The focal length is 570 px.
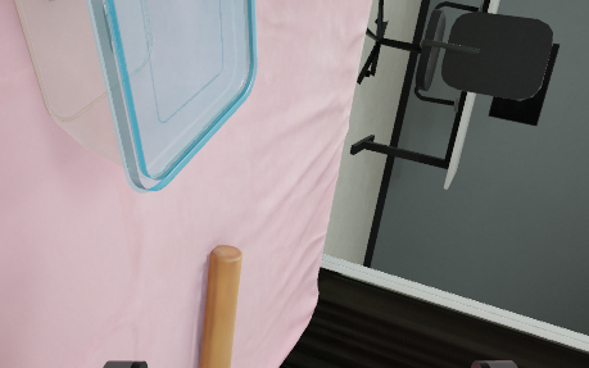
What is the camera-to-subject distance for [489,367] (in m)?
0.105

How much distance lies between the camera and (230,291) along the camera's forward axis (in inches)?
19.04

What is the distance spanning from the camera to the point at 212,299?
1.594 ft

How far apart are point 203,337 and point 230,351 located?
0.027 m

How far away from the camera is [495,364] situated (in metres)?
0.106

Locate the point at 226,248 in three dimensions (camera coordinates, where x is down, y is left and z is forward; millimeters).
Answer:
(54, 58, 489)

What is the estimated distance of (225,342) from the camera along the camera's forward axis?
501mm

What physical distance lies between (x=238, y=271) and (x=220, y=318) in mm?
45

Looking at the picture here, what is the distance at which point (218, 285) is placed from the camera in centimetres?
48.0

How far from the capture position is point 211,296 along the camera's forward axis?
0.486 metres

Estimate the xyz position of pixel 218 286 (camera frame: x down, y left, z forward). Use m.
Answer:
(0.085, 0.063, 0.480)

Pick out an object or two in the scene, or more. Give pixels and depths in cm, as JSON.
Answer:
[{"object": "brown wooden rolling pin", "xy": [216, 310], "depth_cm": 48.8}]

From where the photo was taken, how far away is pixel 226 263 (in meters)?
0.472
